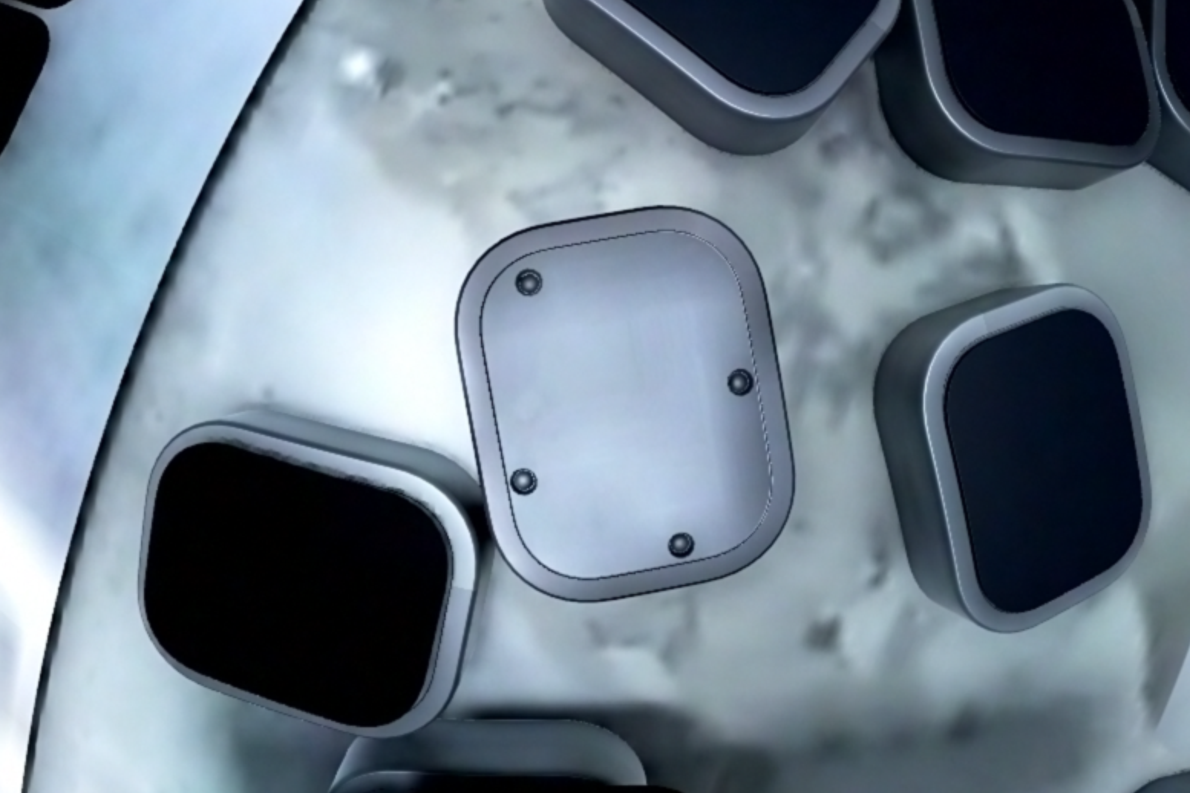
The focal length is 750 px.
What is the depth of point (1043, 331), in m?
0.114
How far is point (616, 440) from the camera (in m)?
0.116
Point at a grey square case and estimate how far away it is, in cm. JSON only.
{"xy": [651, 409], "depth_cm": 11.6}
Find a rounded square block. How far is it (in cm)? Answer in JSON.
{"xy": [1017, 461], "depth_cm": 11.4}
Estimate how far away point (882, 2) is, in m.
0.116
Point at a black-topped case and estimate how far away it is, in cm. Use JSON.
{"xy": [1019, 49], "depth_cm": 11.4}
